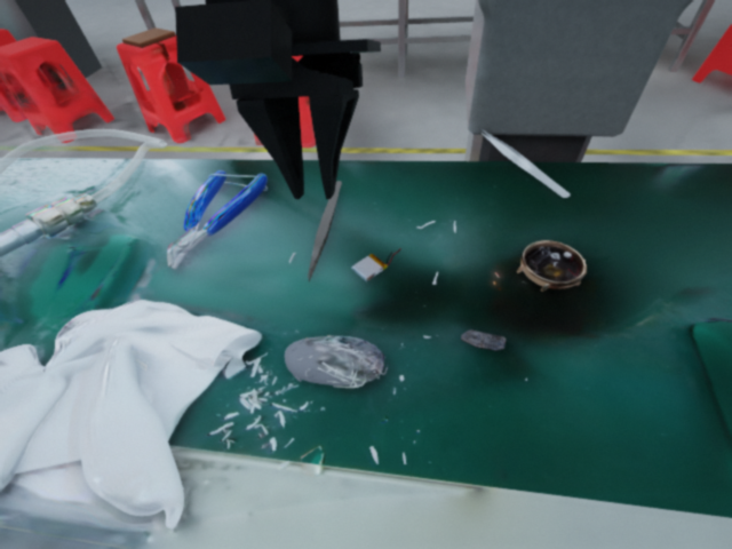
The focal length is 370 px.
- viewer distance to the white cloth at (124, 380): 22.2 centimeters
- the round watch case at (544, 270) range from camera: 27.4 centimeters
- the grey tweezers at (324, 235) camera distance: 31.1 centimeters
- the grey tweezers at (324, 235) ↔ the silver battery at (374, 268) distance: 5.8 centimeters
